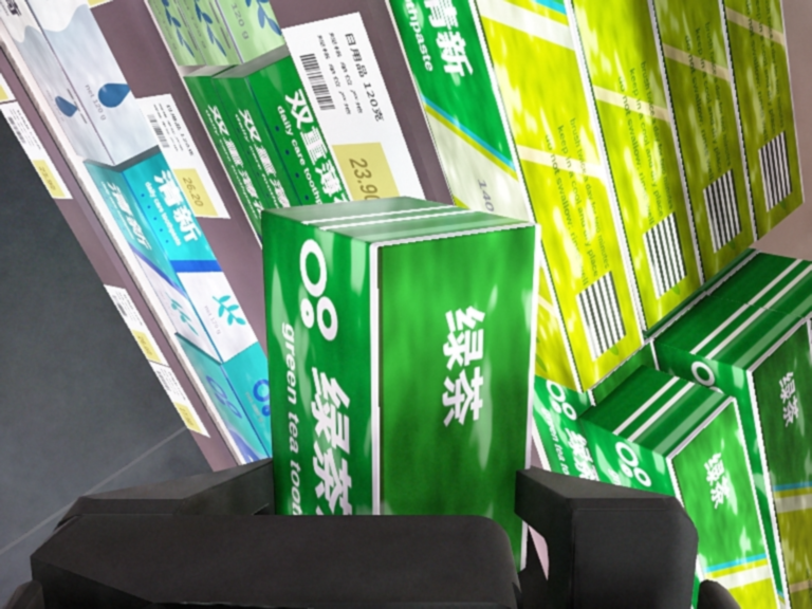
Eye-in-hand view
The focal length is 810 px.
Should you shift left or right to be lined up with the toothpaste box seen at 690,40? Right.
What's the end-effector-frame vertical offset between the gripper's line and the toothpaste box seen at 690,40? Move 4 inches up.
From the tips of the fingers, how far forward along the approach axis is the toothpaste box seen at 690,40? That'd be 5 inches.
